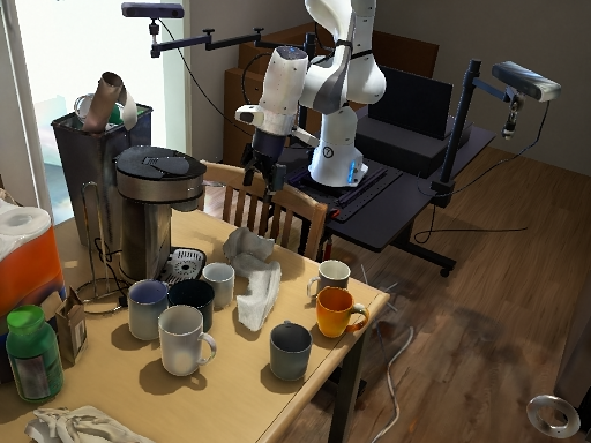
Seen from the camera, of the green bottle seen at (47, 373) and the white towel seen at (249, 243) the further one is the white towel.
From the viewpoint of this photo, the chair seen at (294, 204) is 1.63 metres away.
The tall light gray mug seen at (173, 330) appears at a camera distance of 1.16 metres.
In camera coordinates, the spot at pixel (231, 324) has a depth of 1.28 metres.
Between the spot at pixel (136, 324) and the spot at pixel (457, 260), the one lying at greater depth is the spot at pixel (457, 260).
